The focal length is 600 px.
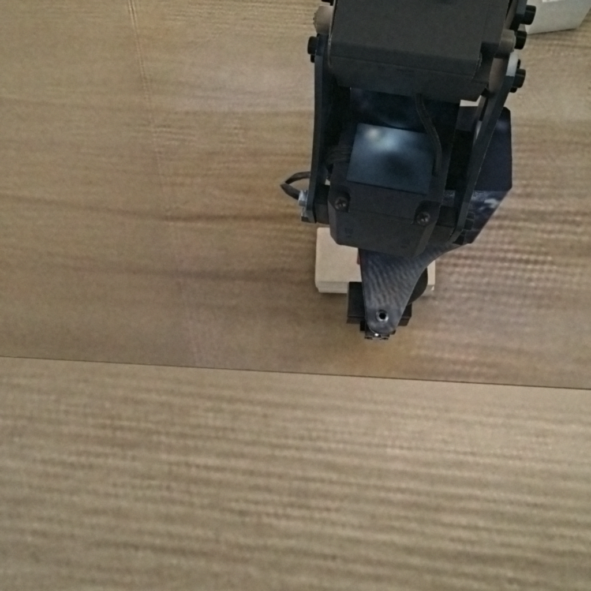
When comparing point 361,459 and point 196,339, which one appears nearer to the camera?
point 361,459

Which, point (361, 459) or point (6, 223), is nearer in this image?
point (361, 459)

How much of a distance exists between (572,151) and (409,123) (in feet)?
0.726

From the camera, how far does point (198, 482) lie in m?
0.188

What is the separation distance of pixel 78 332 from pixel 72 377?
147mm

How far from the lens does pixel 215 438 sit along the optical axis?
19.0 cm

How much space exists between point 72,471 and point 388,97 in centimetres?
14.9

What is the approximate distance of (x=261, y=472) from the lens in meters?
0.187

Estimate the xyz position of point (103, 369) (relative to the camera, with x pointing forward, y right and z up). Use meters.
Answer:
(0.197, -0.063, -0.024)

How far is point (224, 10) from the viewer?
0.373 m

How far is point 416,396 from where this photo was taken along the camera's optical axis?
0.619 ft

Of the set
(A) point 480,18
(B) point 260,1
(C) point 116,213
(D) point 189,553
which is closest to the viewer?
(A) point 480,18

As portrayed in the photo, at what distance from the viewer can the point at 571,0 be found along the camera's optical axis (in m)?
0.327

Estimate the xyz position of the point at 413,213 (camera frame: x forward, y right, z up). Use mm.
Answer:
(154, 30, 21)

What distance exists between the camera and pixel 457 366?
0.318 metres

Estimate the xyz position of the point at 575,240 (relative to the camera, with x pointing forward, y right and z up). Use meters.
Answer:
(0.327, 0.153, 0.030)

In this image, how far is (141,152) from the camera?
357mm

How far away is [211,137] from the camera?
1.167ft

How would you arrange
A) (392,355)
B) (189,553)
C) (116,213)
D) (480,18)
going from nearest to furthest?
(480,18) < (189,553) < (392,355) < (116,213)

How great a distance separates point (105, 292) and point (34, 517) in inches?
6.66

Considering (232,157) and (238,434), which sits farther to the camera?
(232,157)

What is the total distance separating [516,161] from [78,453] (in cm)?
27.4

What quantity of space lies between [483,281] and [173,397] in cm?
19.8
